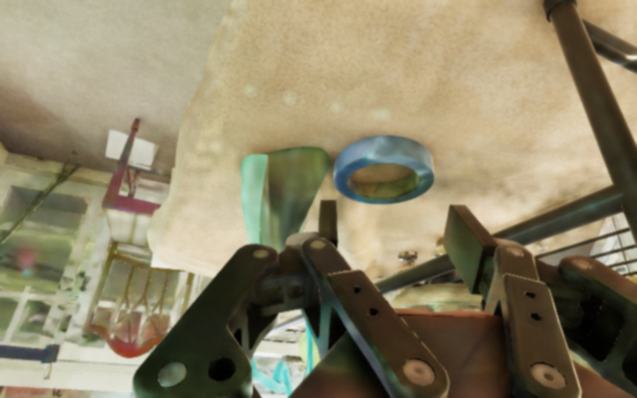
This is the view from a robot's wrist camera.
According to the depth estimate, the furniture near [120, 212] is 142.1 centimeters from the camera.
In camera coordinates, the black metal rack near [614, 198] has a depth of 17.4 centimeters.
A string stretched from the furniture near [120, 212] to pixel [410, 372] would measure 155.9 centimeters.
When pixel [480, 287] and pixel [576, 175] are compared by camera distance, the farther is pixel [576, 175].
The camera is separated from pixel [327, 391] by 7.5 centimeters.
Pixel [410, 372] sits 7.2 centimeters from the camera.
